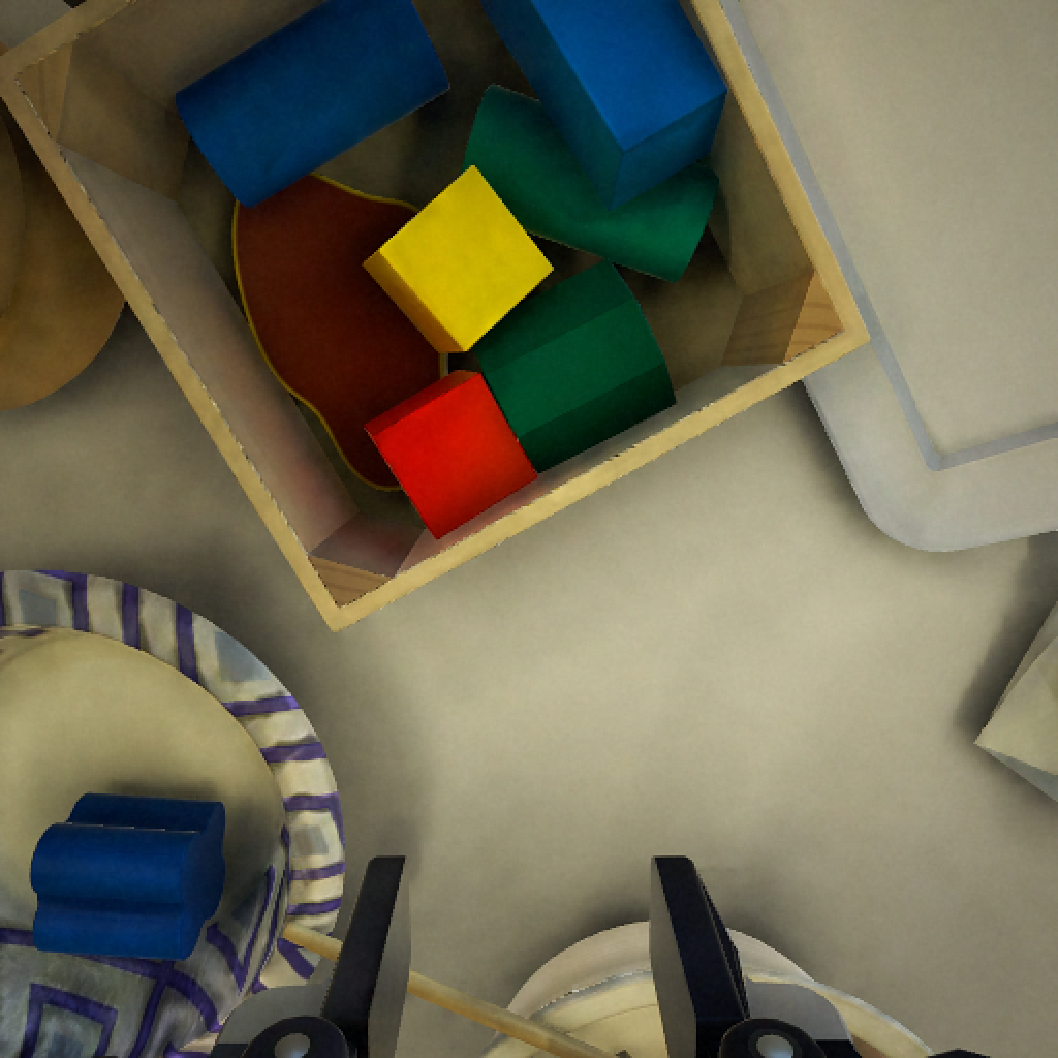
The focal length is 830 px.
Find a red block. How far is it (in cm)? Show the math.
Position in the image: (478, 468)
Edges: (398, 483), (506, 419)
Size in pixels = sqrt((506 - 398)^2 + (483 - 419)^2) = 126 px
Real size: about 2.9 cm
Distance = focal length * real size / size in pixels = 830 * 2.9 / 126 = 19.1 cm
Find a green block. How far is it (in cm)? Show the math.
Position in the image: (602, 362)
Edges: (500, 403), (648, 327)
Size in pixels = sqrt((648 - 500)^2 + (403 - 327)^2) = 166 px
Real size: about 3.8 cm
Distance = focal length * real size / size in pixels = 830 * 3.8 / 166 = 19.0 cm
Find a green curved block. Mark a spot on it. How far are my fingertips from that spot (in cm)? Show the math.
Where the fingertips would meet: at (533, 905), depth: about 14.0 cm
Green curved block: at (521, 141), depth: about 19.0 cm
Forward = object depth - fingertip depth = 19.0 - 14.0 = 5.0 cm
Right of the fingertips: about -0.2 cm
Down from the fingertips: about -15.2 cm
Total distance = sqrt(forward^2 + right^2 + down^2) = sqrt(5.0^2 + (-0.2)^2 + (-15.2)^2) = 16.0 cm
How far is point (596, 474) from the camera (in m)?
0.18
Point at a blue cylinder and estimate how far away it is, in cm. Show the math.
Position in the image: (393, 73)
Edges: (204, 154), (423, 23)
Size in pixels = sqrt((423 - 204)^2 + (154 - 23)^2) = 255 px
Real size: about 5.8 cm
Distance = focal length * real size / size in pixels = 830 * 5.8 / 255 = 18.9 cm
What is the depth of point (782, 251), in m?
0.18
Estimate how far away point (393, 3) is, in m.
0.18
